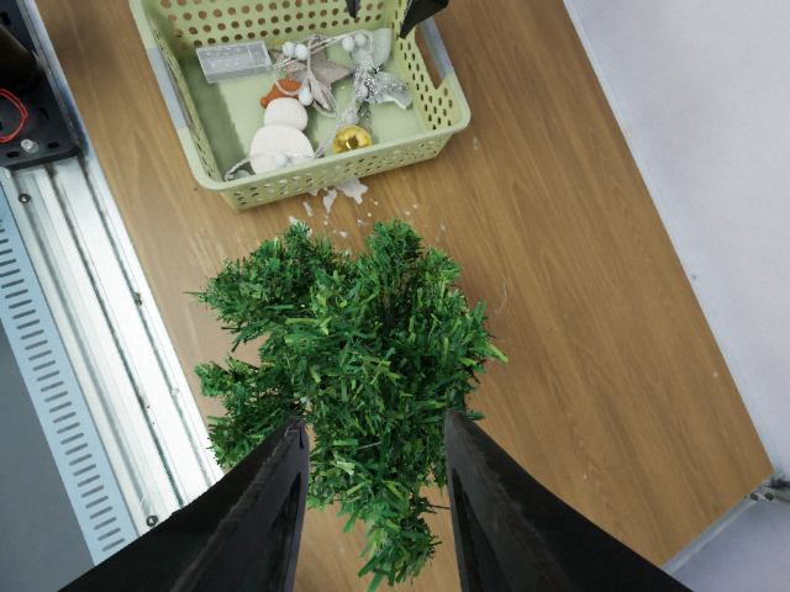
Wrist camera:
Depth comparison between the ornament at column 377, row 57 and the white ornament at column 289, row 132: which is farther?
The ornament.
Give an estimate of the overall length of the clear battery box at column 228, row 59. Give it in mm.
About 77 millimeters.
